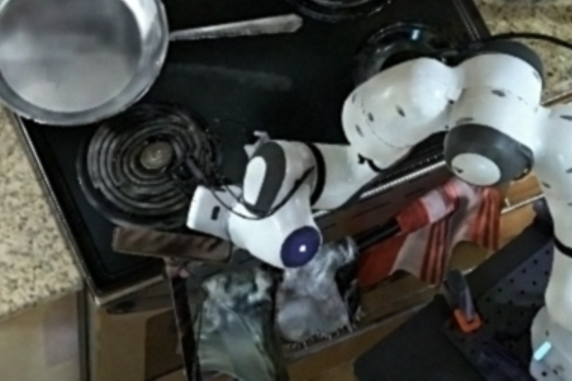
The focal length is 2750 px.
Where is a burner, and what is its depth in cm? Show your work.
Position in the image: (157, 152)
Edges: (111, 172), (199, 137)
Span in pixels = √((199 − 111)² + (172 − 137)²) = 95 px
Real span ≈ 14.8 cm
Depth = focal length × real span / span in pixels = 2750 × 14.8 / 95 = 428.4 cm
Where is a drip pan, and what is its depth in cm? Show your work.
Position in the image: (422, 38)
Edges: (352, 63), (440, 27)
Span in pixels = √((440 − 352)² + (63 − 27)²) = 95 px
Real span ≈ 15.8 cm
Depth = focal length × real span / span in pixels = 2750 × 15.8 / 95 = 457.4 cm
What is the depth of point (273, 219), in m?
3.947
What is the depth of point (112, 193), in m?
4.310
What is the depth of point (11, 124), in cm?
437.9
